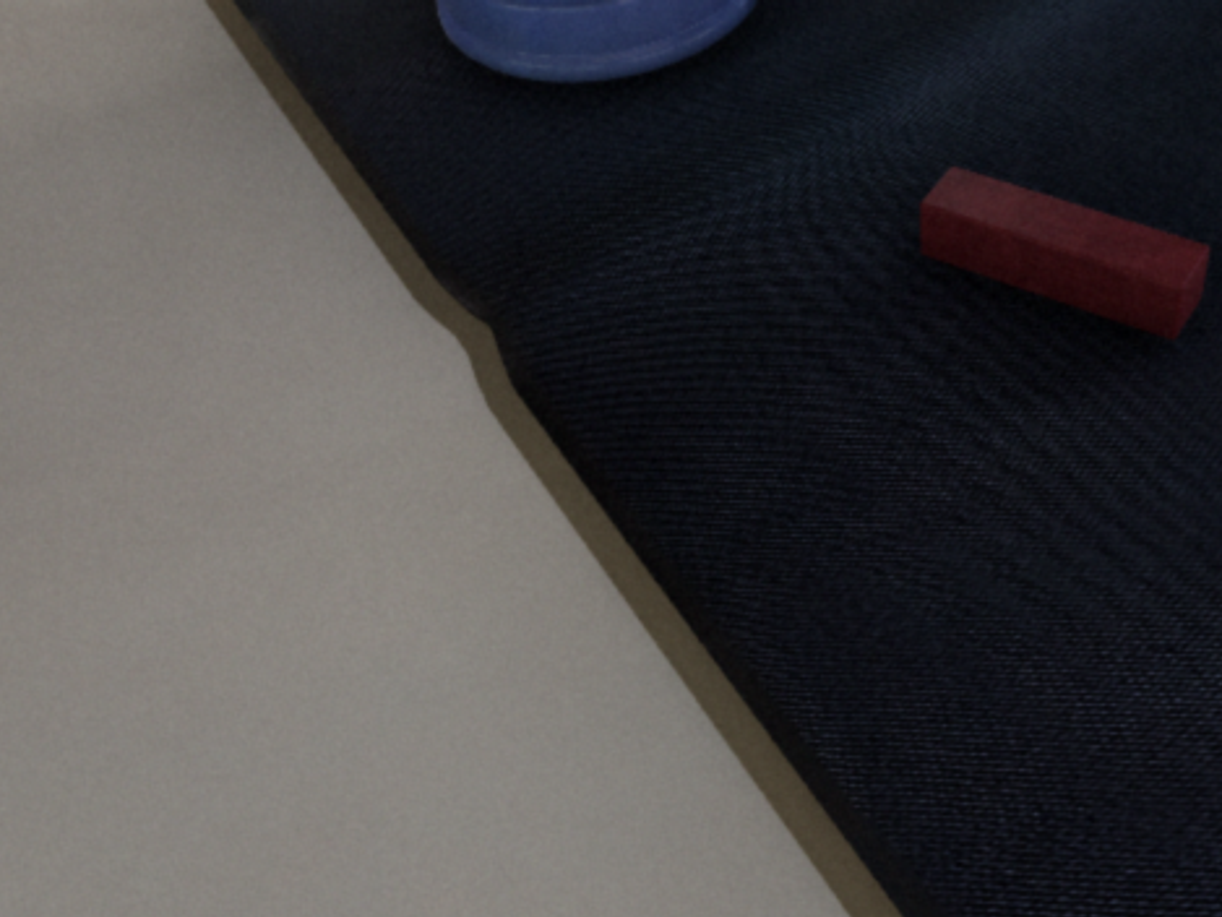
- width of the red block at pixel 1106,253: 0.6 inches
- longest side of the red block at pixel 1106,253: 1.8 inches
